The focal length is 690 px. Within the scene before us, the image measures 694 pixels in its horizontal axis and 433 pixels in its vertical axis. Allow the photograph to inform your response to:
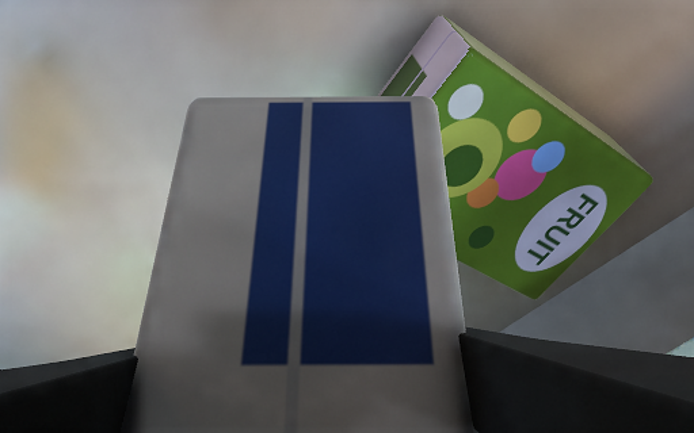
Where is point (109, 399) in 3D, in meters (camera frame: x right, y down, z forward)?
(-0.024, 0.019, 0.070)

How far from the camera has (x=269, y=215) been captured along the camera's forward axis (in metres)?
0.09

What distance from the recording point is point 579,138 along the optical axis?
230 millimetres

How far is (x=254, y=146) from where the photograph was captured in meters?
0.10

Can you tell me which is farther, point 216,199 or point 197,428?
point 216,199

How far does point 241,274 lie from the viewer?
0.280ft

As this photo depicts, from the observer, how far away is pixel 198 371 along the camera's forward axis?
0.253 feet

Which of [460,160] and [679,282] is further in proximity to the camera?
[679,282]

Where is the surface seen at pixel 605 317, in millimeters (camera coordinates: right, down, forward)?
(110, 43, 295)

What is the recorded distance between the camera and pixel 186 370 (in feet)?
0.25

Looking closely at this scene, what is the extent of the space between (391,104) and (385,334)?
4.0 centimetres

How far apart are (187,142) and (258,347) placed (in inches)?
1.41

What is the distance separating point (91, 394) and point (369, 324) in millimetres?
31

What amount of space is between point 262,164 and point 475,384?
4.3 centimetres

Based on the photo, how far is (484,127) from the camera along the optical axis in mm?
222

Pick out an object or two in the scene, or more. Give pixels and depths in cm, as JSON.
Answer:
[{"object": "green carton", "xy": [518, 228], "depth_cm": 24.7}]

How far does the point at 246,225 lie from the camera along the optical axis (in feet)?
0.30
